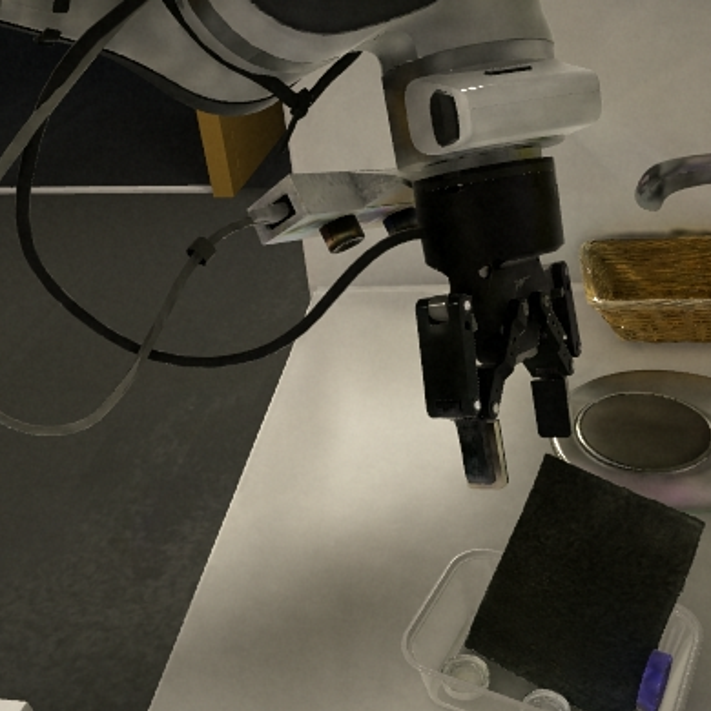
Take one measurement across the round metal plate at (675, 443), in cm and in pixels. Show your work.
Actual size ≈ 11.6 cm
Edges: (582, 431), (710, 431)
Size in the image = 710 − 582 = 128 px
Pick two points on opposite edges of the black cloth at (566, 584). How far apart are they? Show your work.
Actual size ≈ 11.6 cm
Edges: (501, 556), (665, 626)
Size in the image = √((665 − 501)² + (626 − 556)²) = 178 px
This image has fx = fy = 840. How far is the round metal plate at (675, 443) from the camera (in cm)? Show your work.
Depth = focal length × actual size / size in the image = 840 × 11.6 / 128 = 76.1 cm
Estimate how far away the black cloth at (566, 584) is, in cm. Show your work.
Depth = focal length × actual size / size in the image = 840 × 11.6 / 178 = 54.7 cm
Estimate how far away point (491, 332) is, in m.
0.428
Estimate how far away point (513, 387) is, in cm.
86.1
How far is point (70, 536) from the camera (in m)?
2.063
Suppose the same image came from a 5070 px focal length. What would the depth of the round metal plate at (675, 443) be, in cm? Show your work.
Depth = focal length × actual size / size in the image = 5070 × 11.6 / 128 = 459.5 cm
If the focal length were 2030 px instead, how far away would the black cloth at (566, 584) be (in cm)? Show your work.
Depth = focal length × actual size / size in the image = 2030 × 11.6 / 178 = 132.3 cm
